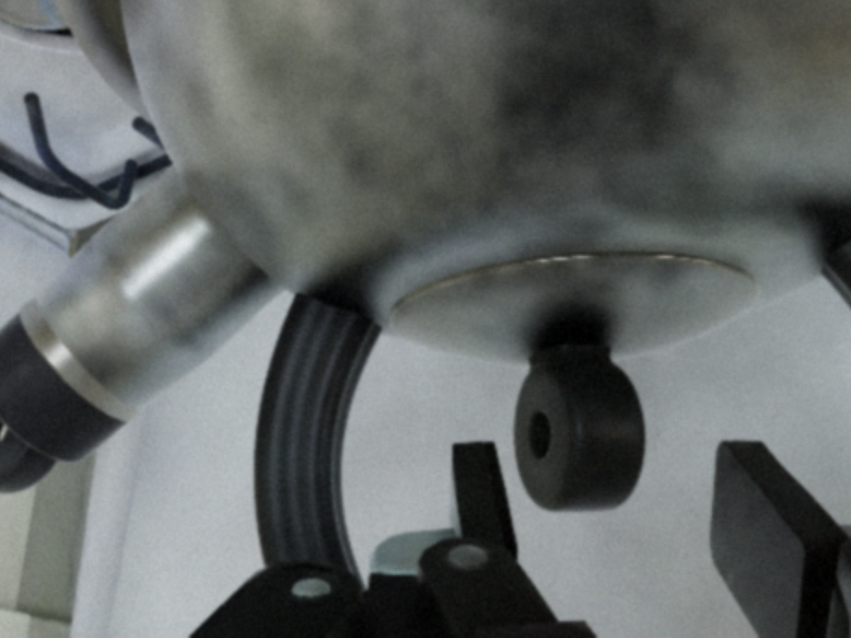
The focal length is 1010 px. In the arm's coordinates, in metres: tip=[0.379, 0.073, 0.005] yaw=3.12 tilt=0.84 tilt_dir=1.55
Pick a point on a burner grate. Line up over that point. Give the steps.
Burner grate: at (58, 171)
Where the gripper would land: (580, 313)
Offset right in the picture ≈ -0.191 m
Offset up in the picture ≈ -0.225 m (measured in the arm's xy plane; from this camera angle, the point appears above the landing spot)
Picture right, in the arm's axes = (cos(yaw), sin(yaw)) = (cos(3.12), sin(3.12)) = (-1.000, 0.022)
Picture up, in the arm's axes = (-sin(yaw), cos(yaw)) = (-0.022, -1.000)
Move = offset right · picture right + offset up · picture up = -0.191 · (-1.000, 0.022) + (-0.225) · (-0.022, -1.000) = (0.196, 0.221) m
New position = tip + move = (0.379, 0.073) + (0.196, 0.221) = (0.575, 0.294) m
Distance to move = √(0.196² + 0.221²) = 0.295 m
Lined up to begin with (within 0.02 m)? 0.295 ≥ 0.02, so no
